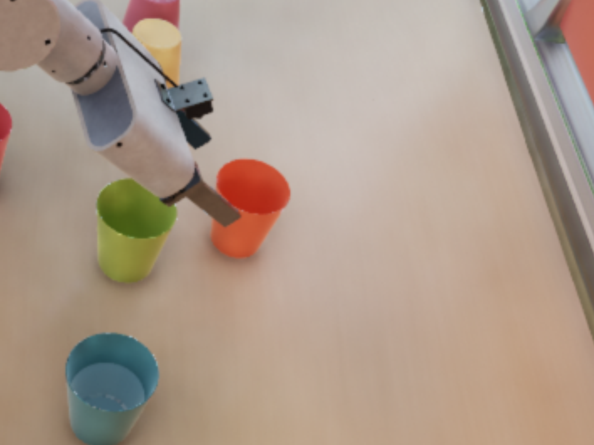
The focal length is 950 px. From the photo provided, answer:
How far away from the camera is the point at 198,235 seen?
0.993 m

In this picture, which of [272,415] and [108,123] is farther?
[272,415]

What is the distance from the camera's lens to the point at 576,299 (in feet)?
3.564

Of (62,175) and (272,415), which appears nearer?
(272,415)

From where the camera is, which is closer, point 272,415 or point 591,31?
point 272,415

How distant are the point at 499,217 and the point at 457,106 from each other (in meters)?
0.191

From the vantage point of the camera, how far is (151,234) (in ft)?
3.090

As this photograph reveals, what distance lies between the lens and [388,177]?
1136 mm

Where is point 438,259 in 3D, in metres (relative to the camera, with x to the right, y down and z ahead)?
(0.158, 0.042, 1.068)

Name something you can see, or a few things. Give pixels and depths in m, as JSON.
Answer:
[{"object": "green plastic cup", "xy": [119, 227], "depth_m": 0.943}, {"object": "blue plastic cup", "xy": [108, 393], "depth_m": 0.788}]

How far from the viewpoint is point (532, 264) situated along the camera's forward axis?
110.5 centimetres

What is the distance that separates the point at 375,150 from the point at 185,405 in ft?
1.453

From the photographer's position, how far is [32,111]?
1046 mm

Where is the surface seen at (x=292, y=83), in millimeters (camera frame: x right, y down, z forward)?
(-6, -174, 1203)

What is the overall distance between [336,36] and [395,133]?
18.5cm

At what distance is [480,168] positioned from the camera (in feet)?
3.913

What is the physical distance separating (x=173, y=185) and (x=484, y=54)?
717 millimetres

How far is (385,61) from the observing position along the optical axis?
4.218 feet
